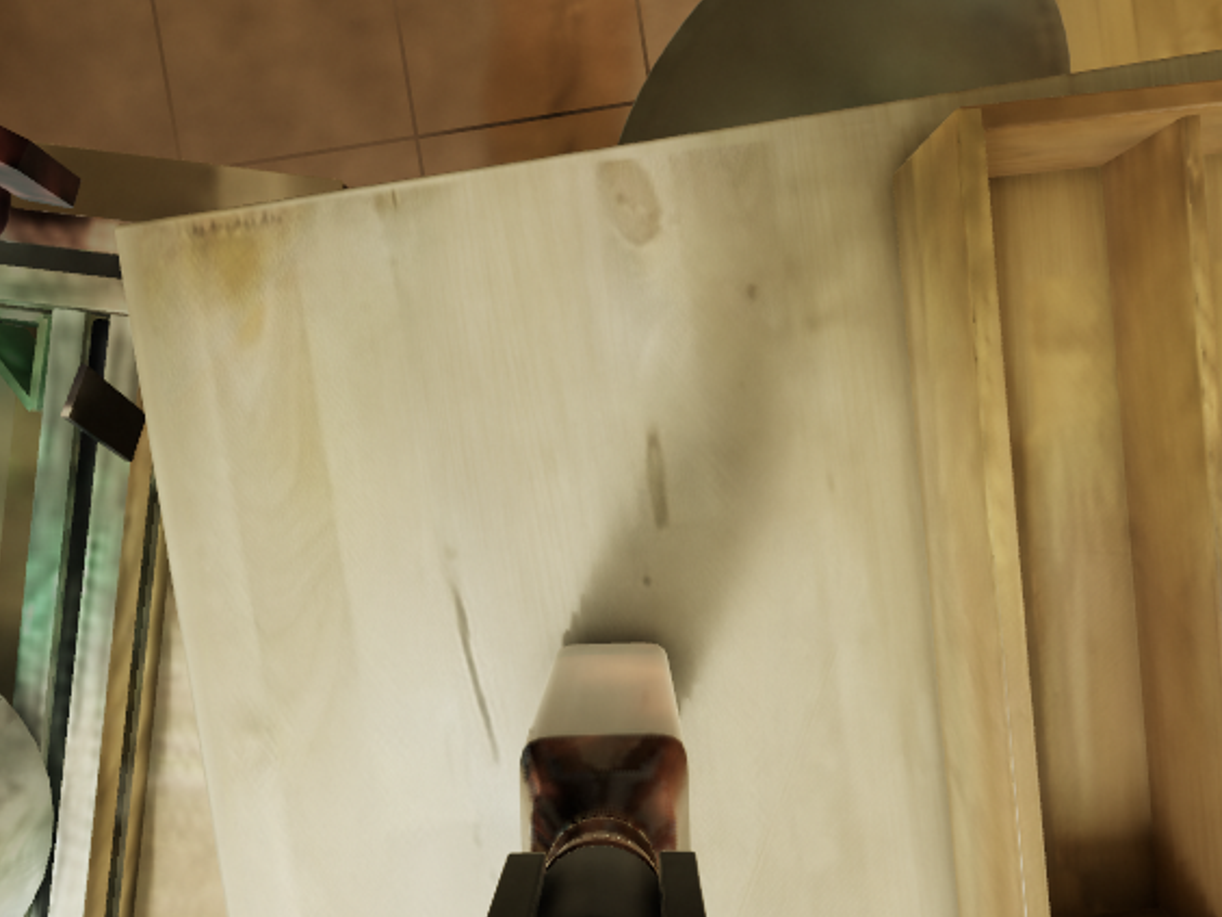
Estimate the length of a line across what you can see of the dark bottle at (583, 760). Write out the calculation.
True size ≈ 3.8 cm
Edges: (520, 760), (686, 760)
Apparent size = 686 − 520 = 166 px
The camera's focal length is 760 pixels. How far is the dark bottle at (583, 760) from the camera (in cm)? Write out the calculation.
Distance = focal length × true size ÷ apparent size = 760 × 3.8 ÷ 166 = 17.4 cm
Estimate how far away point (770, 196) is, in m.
0.26
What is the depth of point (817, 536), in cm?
26.7
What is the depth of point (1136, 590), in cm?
25.7
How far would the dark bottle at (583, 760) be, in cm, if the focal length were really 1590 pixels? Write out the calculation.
Distance = focal length × true size ÷ apparent size = 1590 × 3.8 ÷ 166 = 36.4 cm
